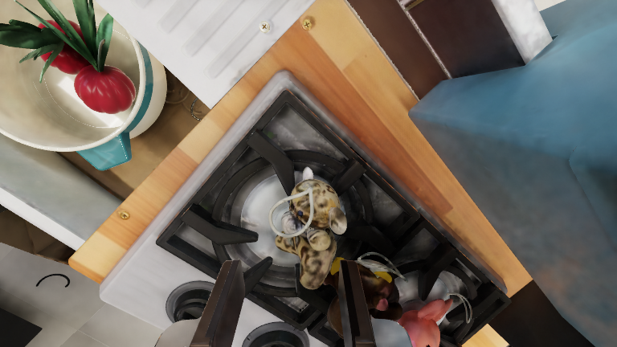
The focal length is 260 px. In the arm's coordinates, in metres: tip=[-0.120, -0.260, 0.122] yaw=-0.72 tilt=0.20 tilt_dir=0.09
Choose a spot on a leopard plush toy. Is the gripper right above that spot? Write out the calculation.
Leopard plush toy: at (319, 250)
Where the gripper would land: (284, 213)
Offset right in the image ≈ 0.017 m
Offset up in the image ≈ -0.003 m
Image right, in the arm's axes = (cos(yaw), sin(yaw)) = (cos(-0.72), sin(-0.72)) = (0.752, -0.659)
Image up, in the arm's axes = (-sin(yaw), cos(yaw)) = (0.659, 0.752)
Move = offset right * image right + offset up * image up = 0.017 * (0.752, -0.659) + (-0.003) * (0.659, 0.752) = (0.011, -0.013) m
Goal = tip + move = (-0.120, -0.260) + (0.011, -0.013) = (-0.109, -0.273) m
Length of the move = sqrt(0.011^2 + (-0.013)^2) = 0.017 m
Lined up (within 0.02 m)? 0.017 < 0.02, so yes
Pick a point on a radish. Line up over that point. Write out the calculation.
Radish: at (90, 81)
Where the gripper would land: (284, 213)
Offset right in the image ≈ -0.147 m
Offset up in the image ≈ 0.092 m
Image right, in the arm's axes = (cos(yaw), sin(yaw)) = (cos(-0.72), sin(-0.72)) = (0.752, -0.659)
Image up, in the arm's axes = (-sin(yaw), cos(yaw)) = (0.659, 0.752)
Move = offset right * image right + offset up * image up = -0.147 * (0.752, -0.659) + 0.092 * (0.659, 0.752) = (-0.050, 0.166) m
Goal = tip + move = (-0.120, -0.260) + (-0.050, 0.166) = (-0.170, -0.094) m
Length of the move = sqrt((-0.050)^2 + 0.166^2) = 0.173 m
Lined up before the move (within 0.02 m)? 0.173 >= 0.02, so no
